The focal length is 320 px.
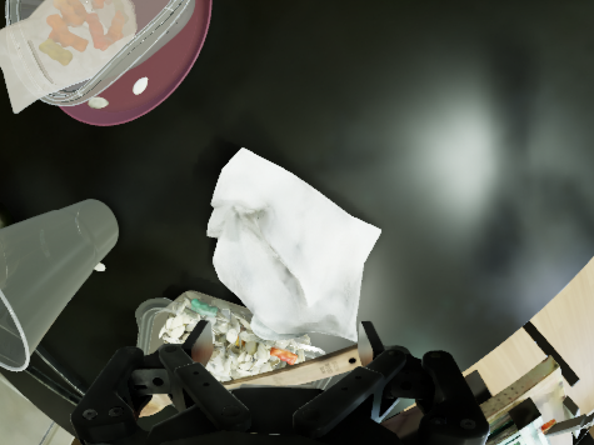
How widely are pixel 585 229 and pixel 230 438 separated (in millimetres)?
448

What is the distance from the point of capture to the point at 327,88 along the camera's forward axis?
0.825 feet

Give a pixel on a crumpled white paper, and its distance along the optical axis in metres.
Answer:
(295, 290), 0.300 metres

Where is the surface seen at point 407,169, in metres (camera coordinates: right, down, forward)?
(0.098, -0.047, 0.274)

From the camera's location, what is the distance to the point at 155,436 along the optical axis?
81 millimetres

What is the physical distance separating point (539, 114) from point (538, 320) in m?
1.450

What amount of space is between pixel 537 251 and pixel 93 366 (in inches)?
23.86

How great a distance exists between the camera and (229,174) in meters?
0.238

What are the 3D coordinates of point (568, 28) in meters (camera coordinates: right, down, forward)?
(0.292, -0.204, 0.214)

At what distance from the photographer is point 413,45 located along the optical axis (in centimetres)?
23.6

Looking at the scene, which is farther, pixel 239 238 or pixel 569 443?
pixel 569 443

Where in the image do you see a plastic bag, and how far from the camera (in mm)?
(75, 29), 169 mm

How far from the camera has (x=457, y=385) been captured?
0.102 meters

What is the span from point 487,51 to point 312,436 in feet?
1.040

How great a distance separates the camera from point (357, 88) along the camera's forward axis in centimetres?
25.1

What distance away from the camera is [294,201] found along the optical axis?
0.271 meters

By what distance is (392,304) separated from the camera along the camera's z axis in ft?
1.064

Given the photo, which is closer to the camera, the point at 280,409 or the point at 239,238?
the point at 280,409

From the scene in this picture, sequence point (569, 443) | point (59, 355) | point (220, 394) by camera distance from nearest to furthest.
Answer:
point (220, 394) → point (59, 355) → point (569, 443)
